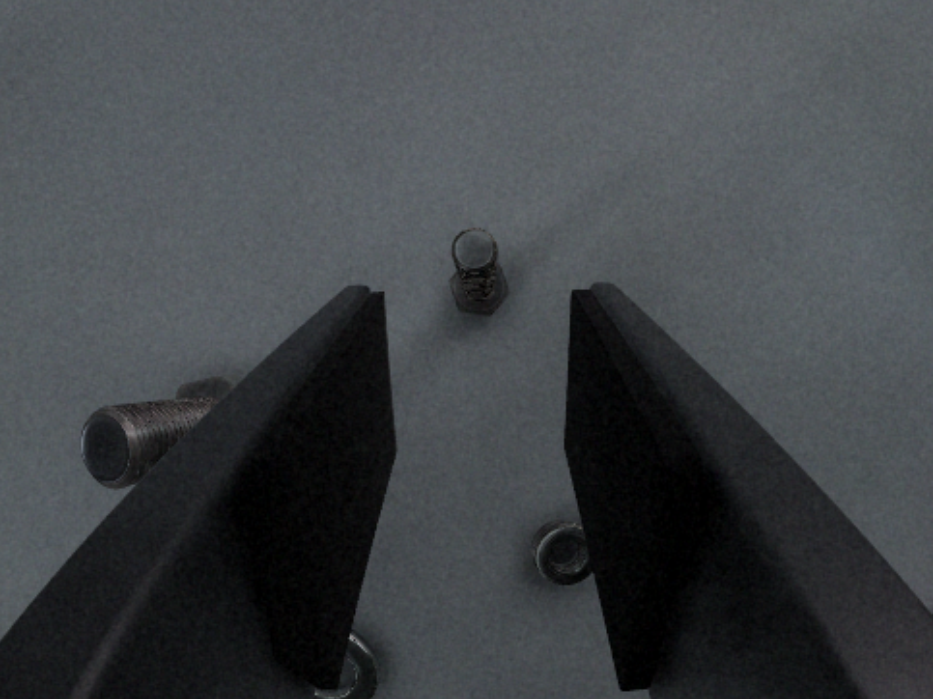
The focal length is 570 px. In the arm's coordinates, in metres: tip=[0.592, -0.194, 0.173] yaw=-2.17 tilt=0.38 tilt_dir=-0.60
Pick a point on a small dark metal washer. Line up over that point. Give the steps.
Small dark metal washer: at (568, 531)
Going straight down, the gripper lands at: (485, 370)
Error right in the image ≈ 0.025 m
Error up in the image ≈ -0.049 m
Image right, in the arm's axes = (cos(yaw), sin(yaw)) = (cos(-2.17), sin(-2.17)) = (-0.564, -0.826)
Image up, in the arm's axes = (-sin(yaw), cos(yaw)) = (0.826, -0.564)
Move = error right × image right + error up × image up = 0.025 × (-0.564, -0.826) + (-0.049) × (0.826, -0.564) = (-0.055, 0.007) m
Target = tip + move = (0.592, -0.194) + (-0.055, 0.007) = (0.537, -0.187) m
Length of the move = √((-0.055)² + 0.007²) = 0.055 m
Lined up to begin with (within 0.02 m)? 0.055 ≥ 0.02, so no
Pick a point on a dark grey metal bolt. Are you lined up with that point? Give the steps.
Dark grey metal bolt: at (468, 248)
Going straight down, the gripper lands at: (485, 370)
Error right in the image ≈ -0.003 m
Error up in the image ≈ 0.026 m
Image right, in the arm's axes = (cos(yaw), sin(yaw)) = (cos(-2.17), sin(-2.17)) = (-0.564, -0.826)
Image up, in the arm's axes = (-sin(yaw), cos(yaw)) = (0.826, -0.564)
Move = error right × image right + error up × image up = -0.003 × (-0.564, -0.826) + 0.026 × (0.826, -0.564) = (0.023, -0.012) m
Target = tip + move = (0.592, -0.194) + (0.023, -0.012) = (0.615, -0.206) m
Length of the move = √(0.023² + (-0.012)²) = 0.026 m
Lined up (within 0.02 m)? 0.026 ≥ 0.02, so no
